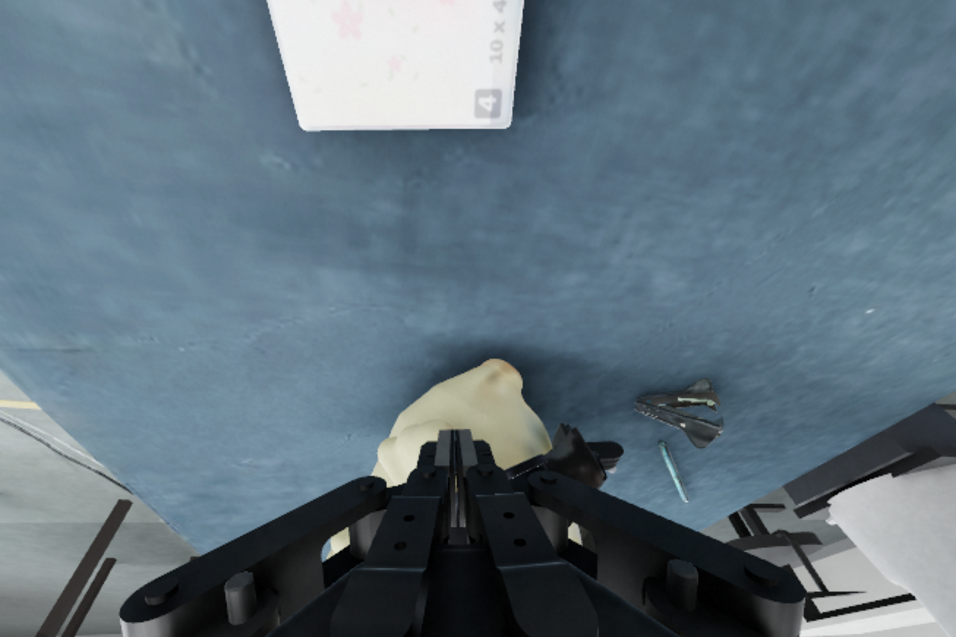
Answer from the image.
pixel (719, 262) position wrt fingertips	15cm right, then 9cm up, then 6cm forward
pixel (404, 450) forward separation from fingertips along the approach axis	3cm
forward gap from fingertips along the approach axis to the black staple remover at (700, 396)	12cm
